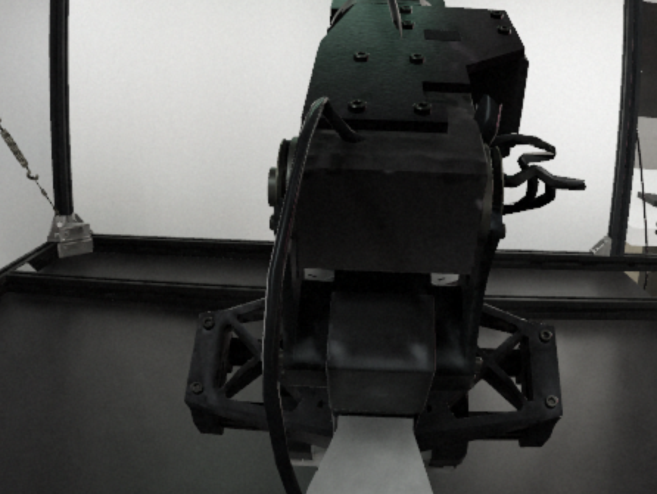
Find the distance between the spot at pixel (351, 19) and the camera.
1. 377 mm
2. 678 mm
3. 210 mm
3. 210 mm
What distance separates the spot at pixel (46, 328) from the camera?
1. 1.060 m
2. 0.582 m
2. 0.582 m
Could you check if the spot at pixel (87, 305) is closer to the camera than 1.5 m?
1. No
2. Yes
2. Yes
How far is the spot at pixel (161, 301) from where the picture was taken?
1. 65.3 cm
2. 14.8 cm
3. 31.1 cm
1. 65.3 cm
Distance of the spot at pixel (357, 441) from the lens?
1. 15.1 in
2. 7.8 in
2. 7.8 in
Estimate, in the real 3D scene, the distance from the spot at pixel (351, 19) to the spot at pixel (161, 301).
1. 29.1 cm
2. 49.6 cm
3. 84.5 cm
2. 49.6 cm
